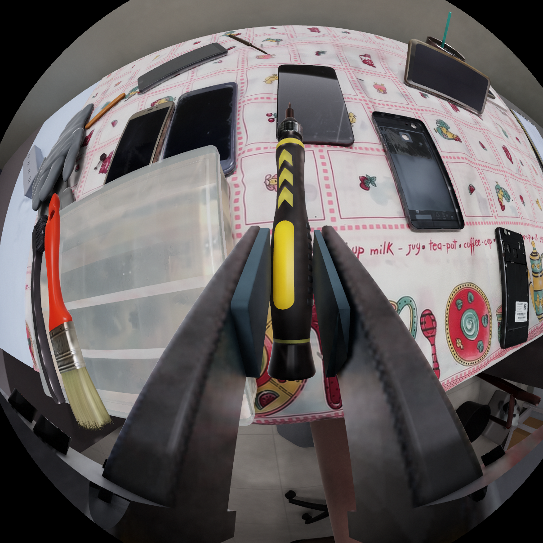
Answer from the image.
The left/right gap between the gripper fingers and the leaning phone @ (x=420, y=66) measures 0.197 m right.
Lining up the fingers on the black phone back cover @ (x=408, y=158) means moving them 0.127 m right and 0.050 m up.
In the eye-in-hand camera, the up/down gap between the gripper's aim and the leaning phone @ (x=420, y=66) is 0.220 m up.
